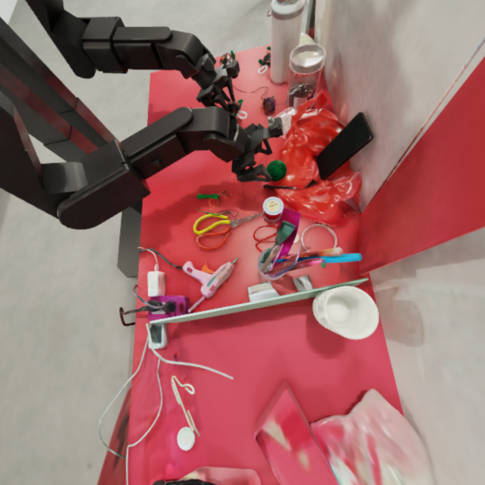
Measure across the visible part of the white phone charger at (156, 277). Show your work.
Real size ~ 8.3 cm
Edges: (156, 264), (156, 296)
Size in the image = 296 - 264 = 32 px
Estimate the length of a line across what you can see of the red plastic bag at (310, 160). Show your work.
Real size ~ 31.5 cm
Edges: (295, 112), (331, 226)
Size in the image = sqrt((331 - 295)**2 + (226 - 112)**2) = 120 px
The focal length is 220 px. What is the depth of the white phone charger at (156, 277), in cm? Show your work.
Depth = focal length * real size / size in the image = 220 * 8.3 / 32 = 57.1 cm
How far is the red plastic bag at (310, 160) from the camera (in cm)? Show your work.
Depth = focal length * real size / size in the image = 220 * 31.5 / 120 = 57.8 cm
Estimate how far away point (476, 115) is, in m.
0.195
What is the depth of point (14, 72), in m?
0.470
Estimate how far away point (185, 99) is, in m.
0.797
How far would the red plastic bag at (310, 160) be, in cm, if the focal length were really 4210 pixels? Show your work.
Depth = focal length * real size / size in the image = 4210 * 31.5 / 120 = 1105.1 cm
